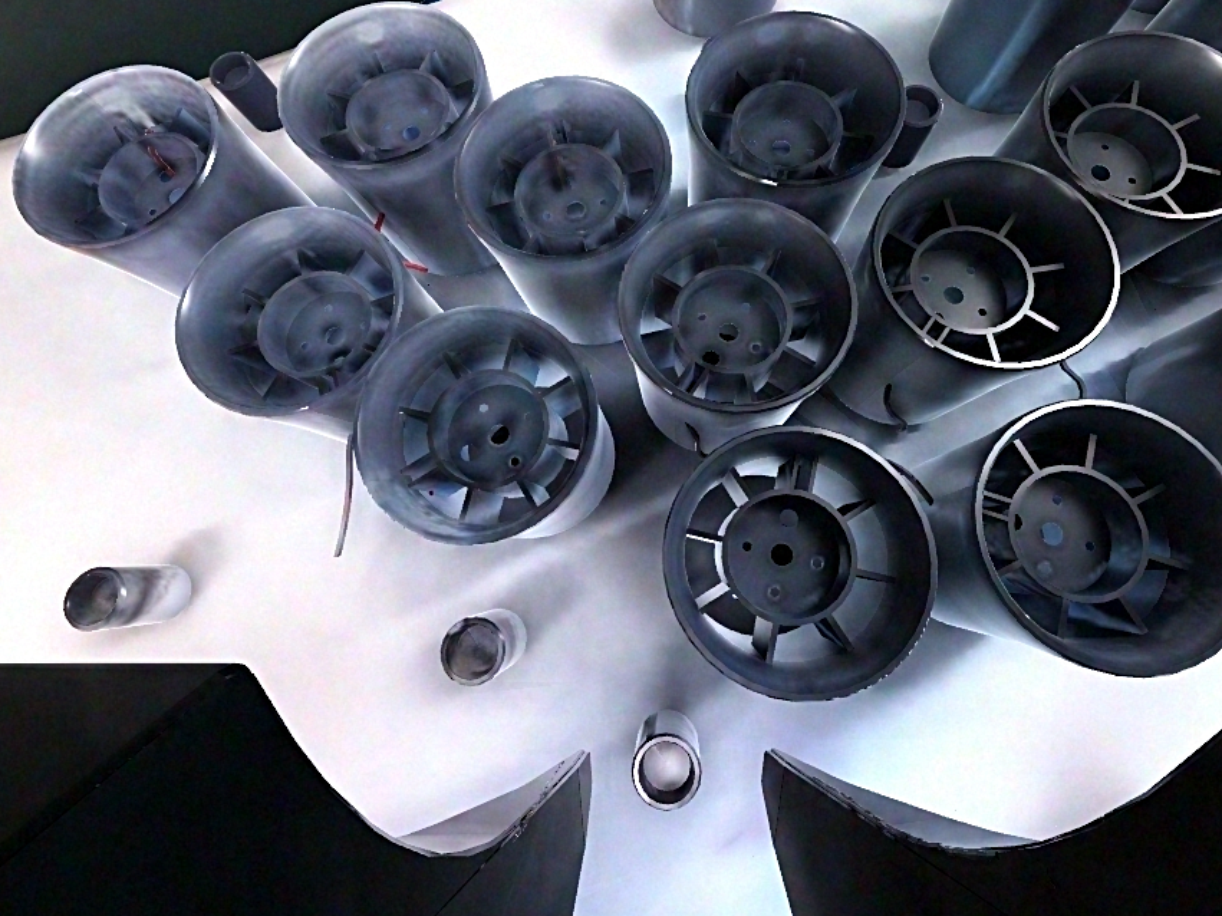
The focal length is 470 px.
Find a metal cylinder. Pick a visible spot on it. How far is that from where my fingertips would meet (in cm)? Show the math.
Where the fingertips would meet: pixel (676, 742), depth: about 11.4 cm
Metal cylinder: pixel (659, 781), depth: about 12.2 cm
Ahead = object depth - fingertip depth = 12.2 - 11.4 = 0.8 cm
Right of the fingertips: about -0.4 cm
Down from the fingertips: about 1.5 cm
Straight-line distance = sqrt(ahead^2 + right^2 + down^2) = sqrt(0.8^2 + (-0.4)^2 + 1.5^2) = 1.7 cm
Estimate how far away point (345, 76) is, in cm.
14.0
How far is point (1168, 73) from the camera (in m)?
0.124
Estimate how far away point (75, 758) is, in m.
0.018
